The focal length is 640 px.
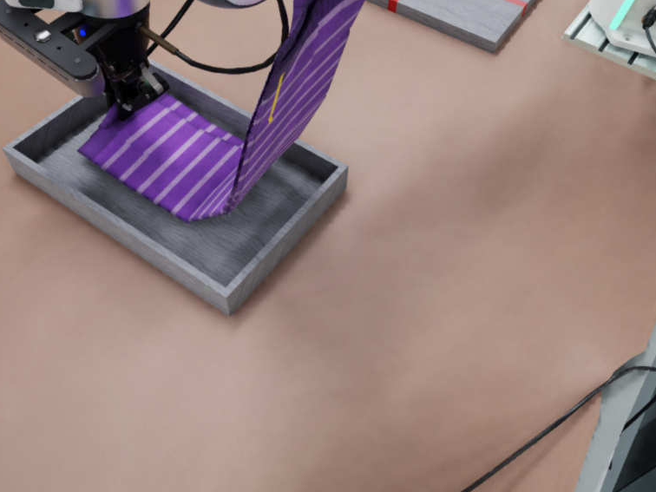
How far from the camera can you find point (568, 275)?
2.287 ft

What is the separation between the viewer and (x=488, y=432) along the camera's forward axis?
1.956 ft

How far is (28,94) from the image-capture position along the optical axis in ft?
2.711

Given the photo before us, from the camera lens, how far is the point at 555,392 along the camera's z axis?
2.030 feet

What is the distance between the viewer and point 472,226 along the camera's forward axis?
2.396ft

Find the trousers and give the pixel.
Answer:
[186,154]

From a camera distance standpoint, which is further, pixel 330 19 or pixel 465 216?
pixel 465 216

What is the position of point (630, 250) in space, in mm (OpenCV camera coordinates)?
(343, 5, 719)

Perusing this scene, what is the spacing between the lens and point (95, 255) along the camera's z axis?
69.1 cm

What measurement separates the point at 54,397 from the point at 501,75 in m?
0.684

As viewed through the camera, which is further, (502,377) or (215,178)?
(215,178)

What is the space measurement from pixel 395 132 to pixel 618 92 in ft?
1.085

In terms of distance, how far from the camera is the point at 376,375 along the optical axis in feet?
2.048

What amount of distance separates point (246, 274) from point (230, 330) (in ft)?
0.193

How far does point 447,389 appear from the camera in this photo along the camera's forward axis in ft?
2.030

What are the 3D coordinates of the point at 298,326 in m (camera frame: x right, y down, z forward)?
(-0.029, 0.081, 0.651)

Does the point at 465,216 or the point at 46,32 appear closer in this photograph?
the point at 46,32

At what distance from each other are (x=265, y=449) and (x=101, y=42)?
0.418 m
